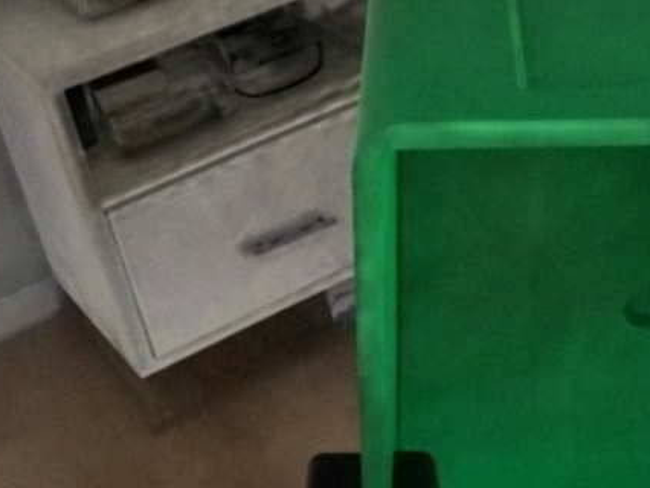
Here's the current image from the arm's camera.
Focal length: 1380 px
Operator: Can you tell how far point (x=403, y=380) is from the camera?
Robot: In camera coordinates, point (x=403, y=380) has a depth of 0.19 m.
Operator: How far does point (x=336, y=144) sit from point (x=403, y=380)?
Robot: The distance of point (x=403, y=380) from point (x=336, y=144) is about 1.89 m.
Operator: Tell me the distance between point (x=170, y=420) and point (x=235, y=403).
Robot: The actual distance between point (x=170, y=420) and point (x=235, y=403) is close to 0.10 m.
